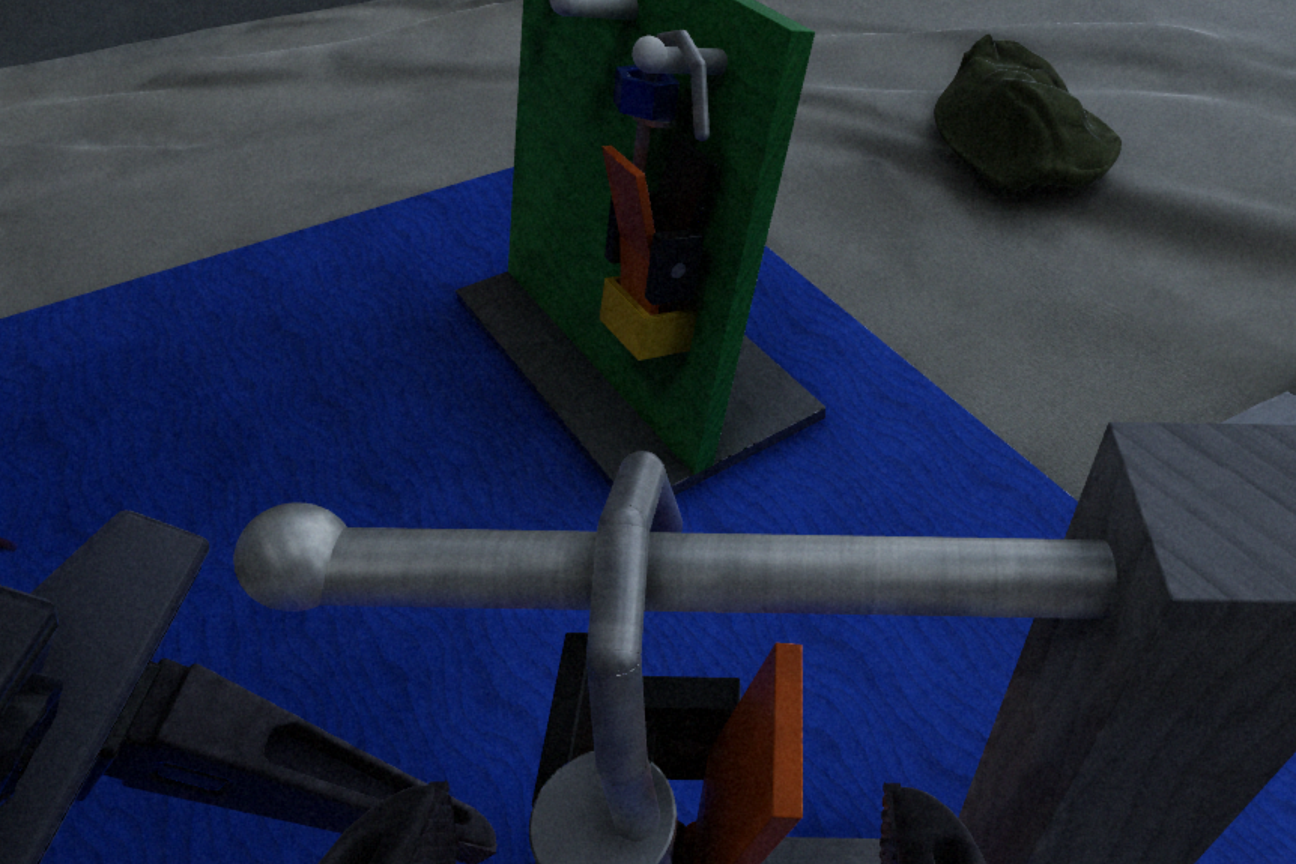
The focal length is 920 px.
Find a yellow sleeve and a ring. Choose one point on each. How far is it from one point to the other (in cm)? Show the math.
Yellow sleeve: pixel (638, 325), depth ≈ 34.2 cm
Ring: pixel (647, 102), depth ≈ 31.2 cm
Gap across the image ≈ 7.2 cm
Depth gap = 34.2 - 31.2 = 3.0 cm
Total distance = sqrt(gap across the image^2 + depth gap^2) = sqrt(7.2^2 + 3.0^2) = 7.8 cm
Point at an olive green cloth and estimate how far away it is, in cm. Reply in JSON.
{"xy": [1011, 90], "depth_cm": 57.0}
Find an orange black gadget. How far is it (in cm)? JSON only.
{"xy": [651, 233], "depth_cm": 31.9}
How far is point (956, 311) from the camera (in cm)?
51.1
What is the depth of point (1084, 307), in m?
0.509
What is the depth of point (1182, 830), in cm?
11.1
